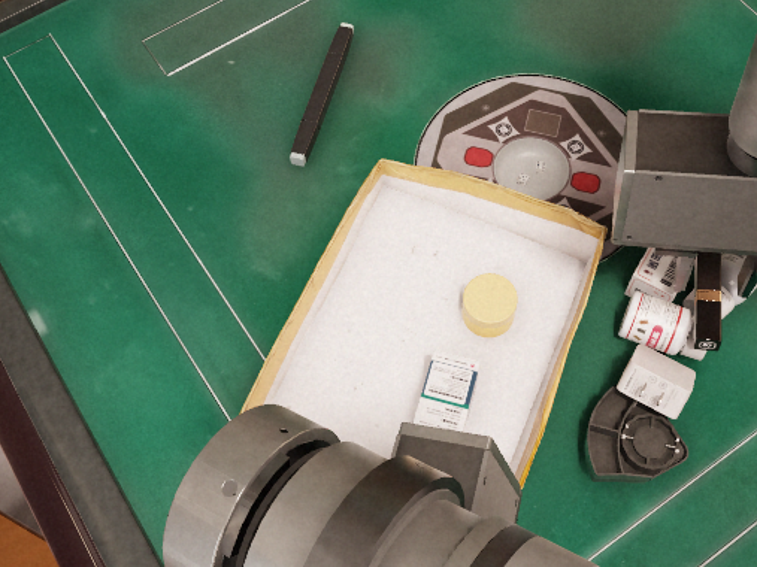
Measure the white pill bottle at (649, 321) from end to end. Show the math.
True size: about 4.6 cm
Edges: (625, 313), (688, 334)
Size in the image = sqrt((688 - 625)^2 + (334 - 313)^2) = 66 px
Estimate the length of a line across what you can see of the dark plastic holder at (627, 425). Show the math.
True size: about 6.1 cm
Edges: (588, 422), (665, 471)
Size in the image = sqrt((665 - 588)^2 + (471 - 422)^2) = 91 px
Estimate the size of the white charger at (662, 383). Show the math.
True size: about 4.5 cm
Edges: (627, 366), (688, 396)
Size in the image = sqrt((688 - 627)^2 + (396 - 366)^2) = 68 px
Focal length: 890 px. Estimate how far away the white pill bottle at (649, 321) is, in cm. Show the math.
Distance from the camera = focal length * true size / size in the image = 890 * 4.6 / 66 = 62.0 cm
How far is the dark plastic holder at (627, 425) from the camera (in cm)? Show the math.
Distance from the camera = focal length * true size / size in the image = 890 * 6.1 / 91 = 59.7 cm
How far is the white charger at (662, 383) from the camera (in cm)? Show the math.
Distance from the camera = focal length * true size / size in the image = 890 * 4.5 / 68 = 58.9 cm
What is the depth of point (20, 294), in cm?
70.9
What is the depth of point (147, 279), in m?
0.711
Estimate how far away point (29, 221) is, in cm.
73.9
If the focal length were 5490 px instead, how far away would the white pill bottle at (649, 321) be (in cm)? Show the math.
Distance from the camera = focal length * true size / size in the image = 5490 * 4.6 / 66 = 382.6 cm
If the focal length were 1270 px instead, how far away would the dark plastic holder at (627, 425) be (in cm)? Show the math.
Distance from the camera = focal length * true size / size in the image = 1270 * 6.1 / 91 = 85.1 cm
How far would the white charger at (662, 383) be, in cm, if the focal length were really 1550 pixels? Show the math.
Distance from the camera = focal length * true size / size in the image = 1550 * 4.5 / 68 = 102.6 cm
